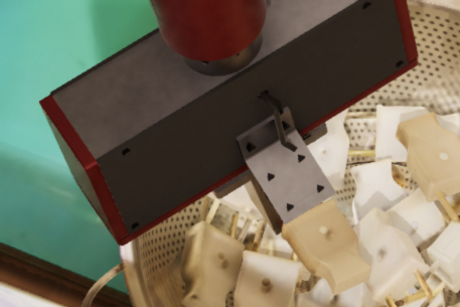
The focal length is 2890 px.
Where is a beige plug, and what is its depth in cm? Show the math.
Position in the image: (312, 239)
Opposite edges: (302, 263), (356, 235)
Apparent size = √((356 − 302)² + (263 − 235)²) = 61 px
Real size ≈ 2.9 cm
Distance from the camera = focal length × real size ÷ apparent size = 2890 × 2.9 ÷ 61 = 137.4 cm
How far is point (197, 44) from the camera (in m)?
1.202
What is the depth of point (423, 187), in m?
1.401
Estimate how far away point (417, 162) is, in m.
1.398
